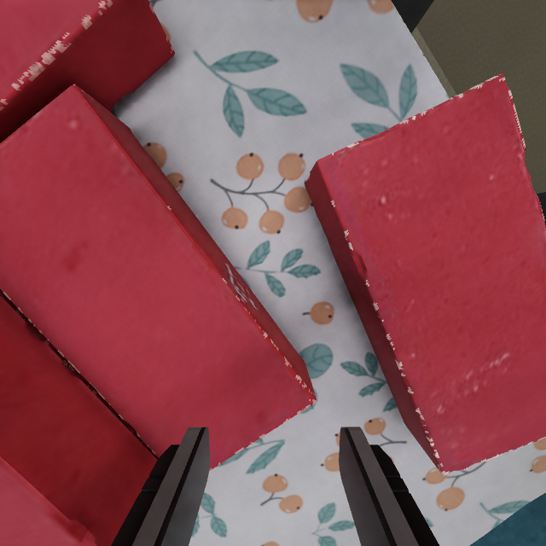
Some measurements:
Question: Calculate the tool-frame translation, excluding approach, that aligns the gripper with the red block seen at (409, 252). In centimetres, please.
Answer: 8.2 right, 7.4 up

Question: Check the distance from my fingertips to pixel (167, 100). In centimetres, please. Number only.
Answer: 22.9

Question: Pixel (229, 354), pixel (299, 502): which is nearer to the fingertips?
Answer: pixel (229, 354)

Question: Along the gripper's pointing direction, how far is the fingertip plane from the red block seen at (409, 252) (centimetres)? Number only.
Answer: 6.1

